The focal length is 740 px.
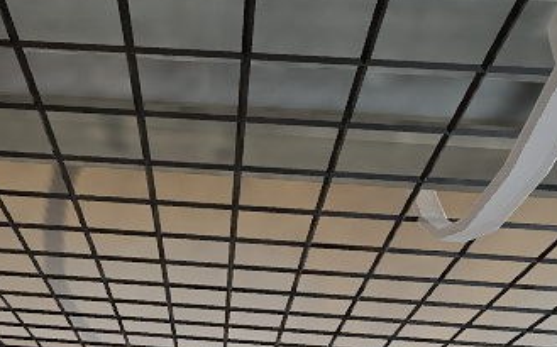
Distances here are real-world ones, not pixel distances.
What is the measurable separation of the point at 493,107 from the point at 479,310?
0.04 meters

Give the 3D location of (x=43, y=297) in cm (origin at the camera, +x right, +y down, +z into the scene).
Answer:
(-3.9, 2.1, 11.9)

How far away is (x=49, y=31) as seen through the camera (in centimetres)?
7.0

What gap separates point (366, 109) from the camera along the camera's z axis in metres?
0.09

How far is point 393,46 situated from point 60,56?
0.04m

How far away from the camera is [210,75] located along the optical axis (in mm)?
86

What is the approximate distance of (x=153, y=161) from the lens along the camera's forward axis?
0.08 meters

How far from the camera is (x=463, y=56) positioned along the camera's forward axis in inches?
2.86

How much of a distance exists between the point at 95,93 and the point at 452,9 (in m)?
0.04

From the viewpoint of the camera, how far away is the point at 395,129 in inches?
2.78

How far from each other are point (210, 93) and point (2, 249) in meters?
0.04

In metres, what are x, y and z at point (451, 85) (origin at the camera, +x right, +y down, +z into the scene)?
(0.019, -0.010, 0.087)

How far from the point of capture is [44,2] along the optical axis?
0.07 metres

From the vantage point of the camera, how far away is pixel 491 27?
70mm

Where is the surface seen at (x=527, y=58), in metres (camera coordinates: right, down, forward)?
(0.023, -0.011, 0.073)

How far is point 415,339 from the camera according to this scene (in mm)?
130
